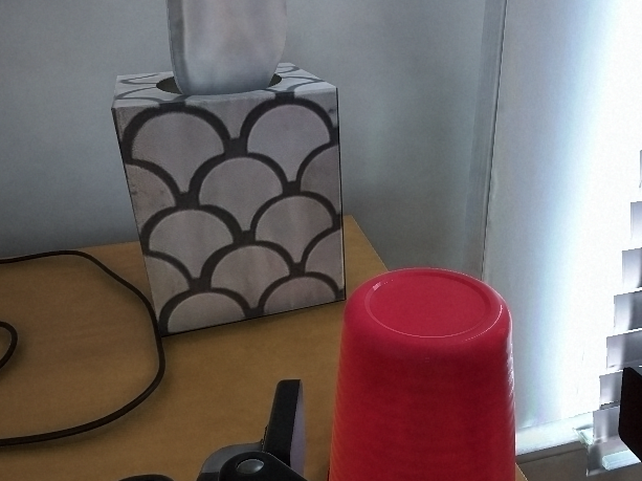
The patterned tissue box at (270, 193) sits 30.8 centimetres from the camera.
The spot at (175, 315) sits 32.1 centimetres from the camera.
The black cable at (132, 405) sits 26.3 centimetres from the camera.
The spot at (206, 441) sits 24.8 centimetres from the camera.
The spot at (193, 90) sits 29.5 centimetres from the camera.
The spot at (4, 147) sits 44.6 centimetres from the camera.
